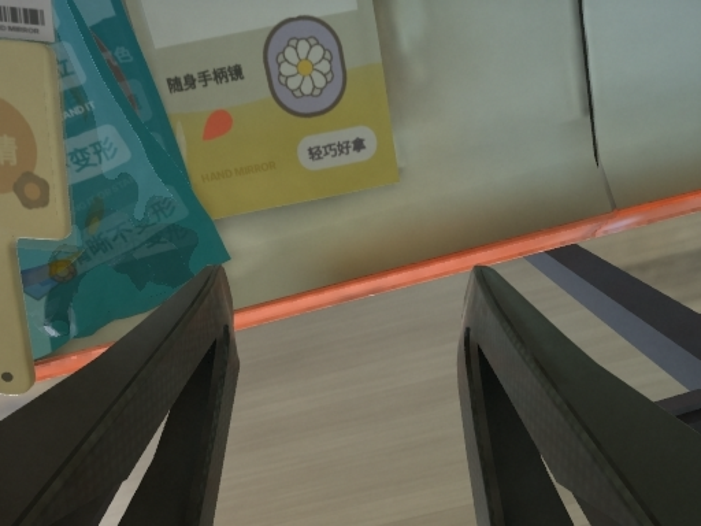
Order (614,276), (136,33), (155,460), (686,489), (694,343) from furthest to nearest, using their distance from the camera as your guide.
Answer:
(614,276), (694,343), (136,33), (155,460), (686,489)

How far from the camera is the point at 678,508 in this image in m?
0.04

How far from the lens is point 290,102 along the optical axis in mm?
244

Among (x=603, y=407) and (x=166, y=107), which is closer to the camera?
(x=603, y=407)

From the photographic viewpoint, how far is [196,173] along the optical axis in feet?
0.83

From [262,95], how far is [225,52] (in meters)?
0.03

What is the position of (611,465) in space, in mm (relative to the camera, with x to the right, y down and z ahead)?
(26, 20, 48)

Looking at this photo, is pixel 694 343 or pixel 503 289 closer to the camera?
pixel 503 289

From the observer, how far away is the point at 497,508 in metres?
0.08

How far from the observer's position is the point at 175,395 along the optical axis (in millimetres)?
70

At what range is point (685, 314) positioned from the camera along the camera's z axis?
437mm

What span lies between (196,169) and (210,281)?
18.3 centimetres

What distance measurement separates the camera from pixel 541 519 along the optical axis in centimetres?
7.9

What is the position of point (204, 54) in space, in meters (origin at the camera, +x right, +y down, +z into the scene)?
(-0.072, -0.103, 0.236)

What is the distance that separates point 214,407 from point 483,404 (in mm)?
51

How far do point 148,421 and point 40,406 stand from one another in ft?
0.04

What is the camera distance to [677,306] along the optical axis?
0.45 metres
